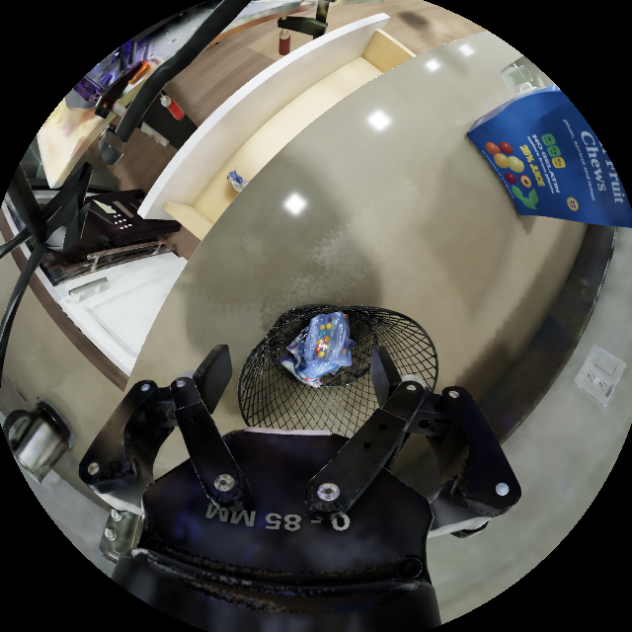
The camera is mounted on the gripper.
**Question:** Relative to the gripper's current aim, how far over and up or down is the surface at (192, 358), in millimeters?
**Answer:** 167 millimetres to the left and 91 millimetres down to line up with the surface at (192, 358).

**Question:** What's the distance between the gripper's fingertips and the blue pack at pixel (326, 343), in millimeters?
**Answer:** Estimated at 128 millimetres.

**Question:** Looking at this wrist-camera photo, should the end effector go up or down to be pointed right at the black wire basket at pixel (327, 309)?
**Answer:** Go up.

**Question:** Please report the left/right offset of the black wire basket at pixel (327, 309) from the gripper. Give it in millimeters.
**Answer:** 18 millimetres to the right.

**Question:** how far left right up down to get on the surface at (238, 351)
Give it in millimeters.
**Answer:** The move is 94 millimetres to the left and 79 millimetres down.

